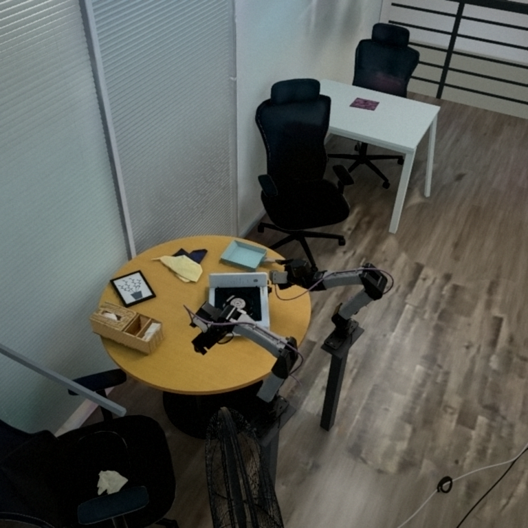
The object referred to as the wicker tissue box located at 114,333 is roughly 0.3m long.
